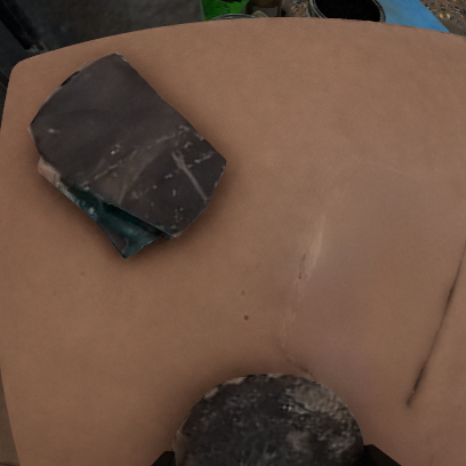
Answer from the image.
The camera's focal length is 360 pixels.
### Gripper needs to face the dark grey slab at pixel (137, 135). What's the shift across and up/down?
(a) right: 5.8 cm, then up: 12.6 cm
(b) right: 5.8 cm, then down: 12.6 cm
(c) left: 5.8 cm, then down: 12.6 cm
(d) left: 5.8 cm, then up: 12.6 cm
d

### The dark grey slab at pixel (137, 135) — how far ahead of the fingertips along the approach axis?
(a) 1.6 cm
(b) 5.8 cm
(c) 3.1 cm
b

